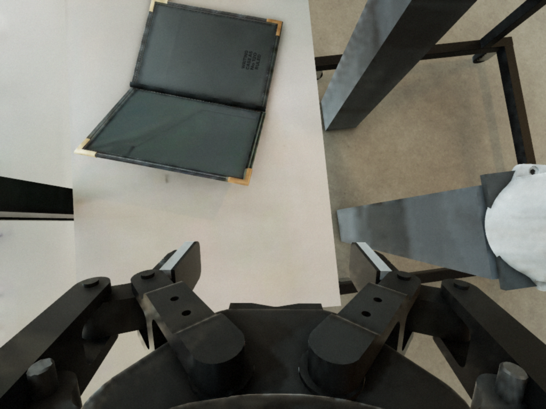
what correction lines the end effector up with the black diary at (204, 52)? horizontal and vertical
[cm]
The move is 11.3 cm to the left and 20.7 cm up.
For alignment with the surface at (540, 241), is a rightward move of the end effector required? (yes/no)
yes
would 30 cm of forward travel leave the gripper short of the surface at (540, 241)
(yes/no)
no
Moving forward 30 cm along where it's aimed, does the hand stay short of the surface at (536, 233)? (yes/no)
no
